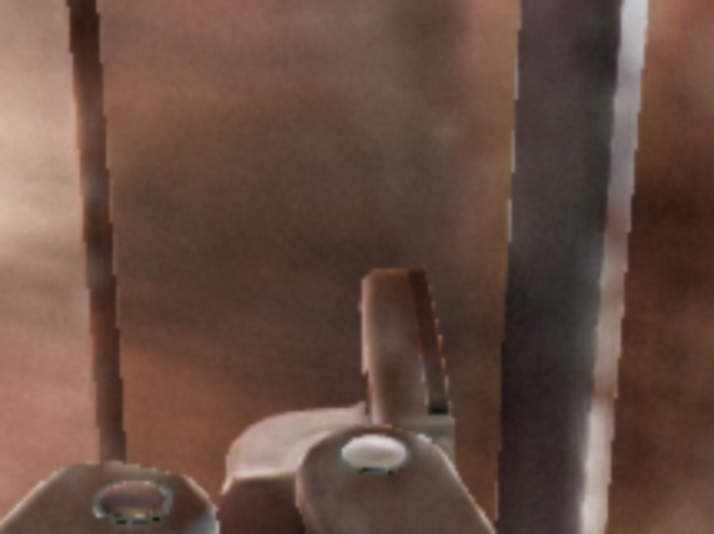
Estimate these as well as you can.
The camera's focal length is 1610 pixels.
depth to pixel (645, 406) (cm) ... 19.4
pixel (479, 121) distance from lens (cm) ... 19.1
measured depth of pixel (689, 230) (cm) ... 18.4
more distant: pixel (599, 223) or pixel (317, 94) ... pixel (317, 94)
pixel (317, 94) ↔ pixel (645, 406) distance (cm) ... 5.6
pixel (187, 230) depth (cm) ... 21.7
